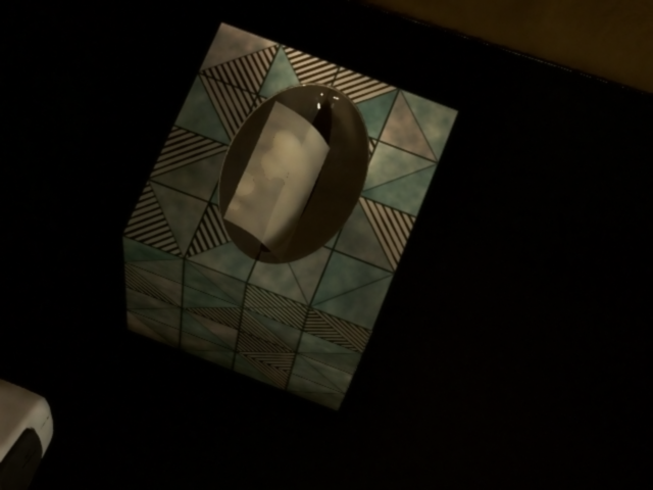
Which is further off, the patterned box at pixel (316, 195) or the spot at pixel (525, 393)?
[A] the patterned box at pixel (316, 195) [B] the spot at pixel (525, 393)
B
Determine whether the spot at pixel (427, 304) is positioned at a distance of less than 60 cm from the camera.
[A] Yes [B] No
B
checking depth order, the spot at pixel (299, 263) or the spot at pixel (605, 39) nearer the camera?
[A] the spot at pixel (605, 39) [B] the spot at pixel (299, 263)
B
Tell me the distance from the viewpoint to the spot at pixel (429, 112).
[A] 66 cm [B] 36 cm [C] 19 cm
A
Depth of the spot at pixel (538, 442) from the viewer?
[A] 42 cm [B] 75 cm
B
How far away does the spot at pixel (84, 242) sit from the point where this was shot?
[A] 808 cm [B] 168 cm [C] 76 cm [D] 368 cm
C
